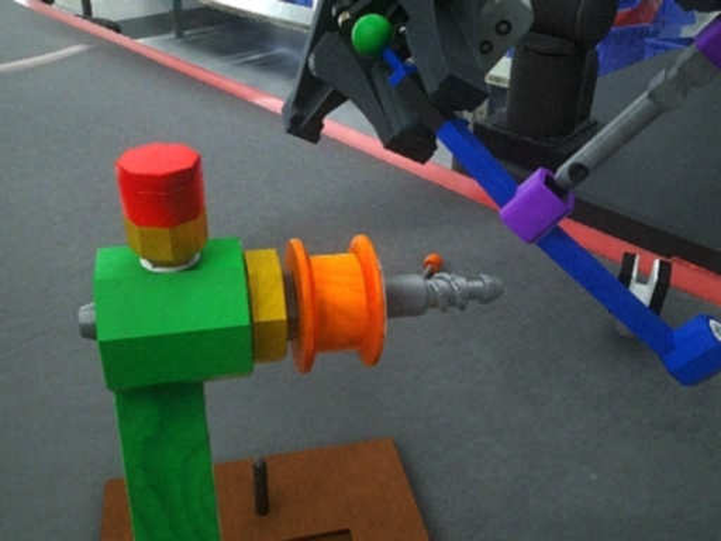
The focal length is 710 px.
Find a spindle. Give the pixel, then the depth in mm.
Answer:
(399,293), 174 mm

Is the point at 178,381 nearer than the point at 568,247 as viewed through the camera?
Yes

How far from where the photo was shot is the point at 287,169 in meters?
0.618

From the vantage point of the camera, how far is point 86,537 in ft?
0.985

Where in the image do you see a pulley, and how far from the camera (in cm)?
(328,309), 16.4 cm

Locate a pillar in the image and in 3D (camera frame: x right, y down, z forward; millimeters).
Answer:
(207, 297), at (-33, 6, 154)

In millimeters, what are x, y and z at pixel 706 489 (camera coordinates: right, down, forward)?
(164, 104, 335)

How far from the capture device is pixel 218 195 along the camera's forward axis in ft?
1.875

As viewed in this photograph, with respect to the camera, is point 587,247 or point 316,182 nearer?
point 587,247

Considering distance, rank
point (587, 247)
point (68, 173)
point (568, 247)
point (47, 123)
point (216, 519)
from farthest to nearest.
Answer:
point (47, 123)
point (68, 173)
point (587, 247)
point (568, 247)
point (216, 519)

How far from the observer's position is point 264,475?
291 millimetres

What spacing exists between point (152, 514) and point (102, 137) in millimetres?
542

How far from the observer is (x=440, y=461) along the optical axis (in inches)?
13.54

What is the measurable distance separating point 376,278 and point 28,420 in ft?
0.879

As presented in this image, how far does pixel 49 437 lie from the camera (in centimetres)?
34.7

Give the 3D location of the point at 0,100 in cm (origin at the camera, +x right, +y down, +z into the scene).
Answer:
(-37.4, -17.6, 73.4)

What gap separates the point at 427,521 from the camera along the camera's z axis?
31.4cm

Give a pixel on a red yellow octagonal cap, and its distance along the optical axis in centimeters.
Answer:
(171,188), 14.2 centimeters

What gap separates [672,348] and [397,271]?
0.224 metres

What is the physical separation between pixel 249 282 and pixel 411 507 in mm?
188

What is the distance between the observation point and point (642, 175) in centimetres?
71.0
